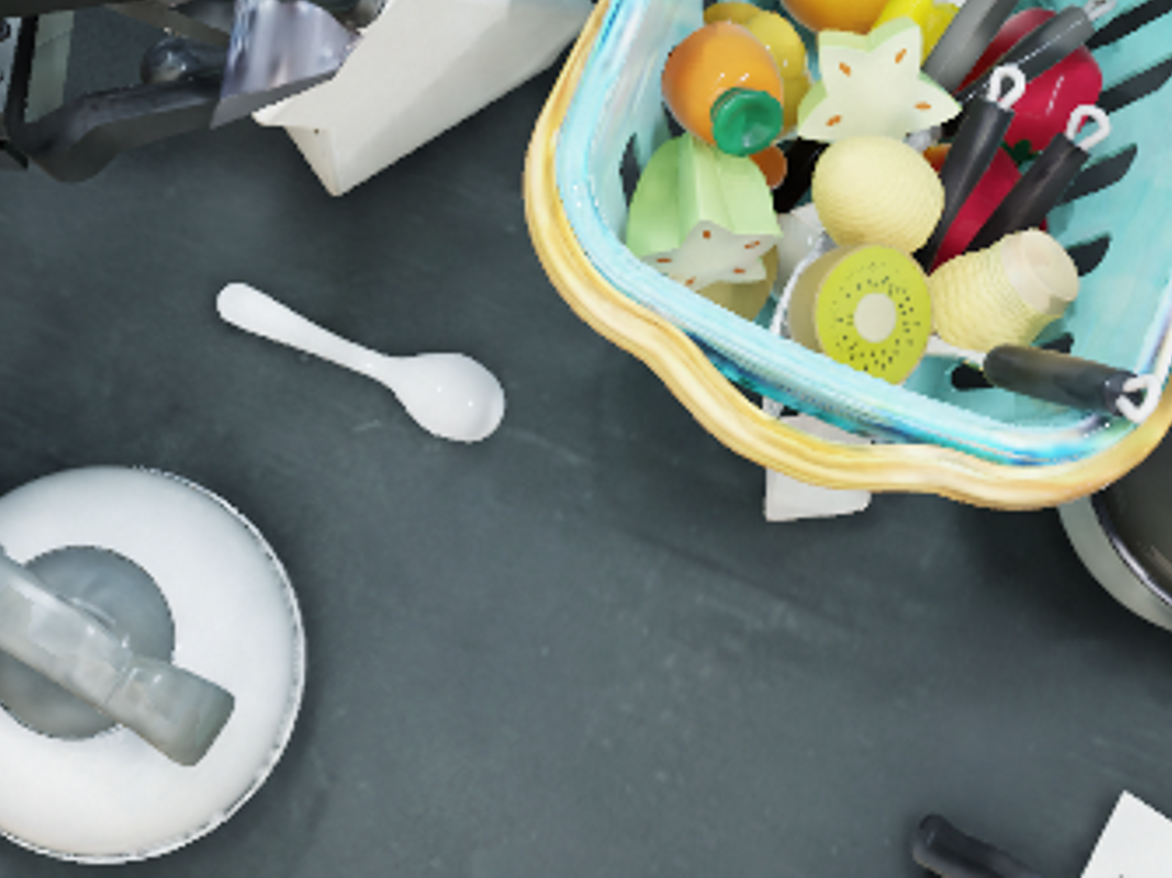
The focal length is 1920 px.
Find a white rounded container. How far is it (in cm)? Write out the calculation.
Pixel: (229, 645)
Opposite edges: (67, 469), (87, 863)
Apparent size = sqrt((87 - 67)^2 + (863 - 469)^2) = 395 px
Actual size: about 11.9 cm
Depth = focal length * actual size / apparent size = 1920 * 11.9 / 395 = 57.8 cm
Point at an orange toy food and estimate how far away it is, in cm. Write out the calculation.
Pixel: (718, 64)
Opposite edges: (679, 42), (776, 139)
Apparent size = sqrt((776 - 679)^2 + (139 - 42)^2) = 137 px
Actual size: about 4.4 cm
Depth = focal length * actual size / apparent size = 1920 * 4.4 / 137 = 61.7 cm
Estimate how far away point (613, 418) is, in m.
0.650
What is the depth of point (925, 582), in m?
0.642
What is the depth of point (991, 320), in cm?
58.0
